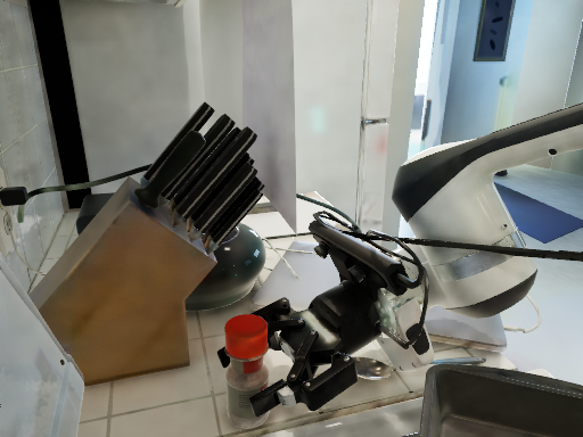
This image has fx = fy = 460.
Question: The spot at pixel [95, 258] is how far from the camera? Measure in inches. Roughly is fine. Digits only.
Answer: 19

Question: I'm trying to figure out if the spot at pixel [344, 151] or the red capped spice jar at [252, 373] is closer to the camera. Which?
Answer: red capped spice jar at [252, 373]

Question: The kitchen knife at [204, 221]: less than 10in from camera? Answer yes or no.
Answer: no

Question: please estimate depth for the spot at pixel [14, 73]
Measure in inches. Roughly is fine. Digits only.
Answer: 31

Question: Let me know the depth of the spot at pixel [147, 279]. Measure in inches. Roughly is fine. Digits only.
Answer: 20

Question: If I'm looking through this camera, how far away is the spot at pixel [433, 215]? Measure in inches. Roughly is fine. Digits only.
Answer: 18

Question: Could you work out the distance between the spot at pixel [433, 215] and the kitchen knife at [204, 221]? Measure in inches. Roughly is fine. Digits only.
Answer: 10

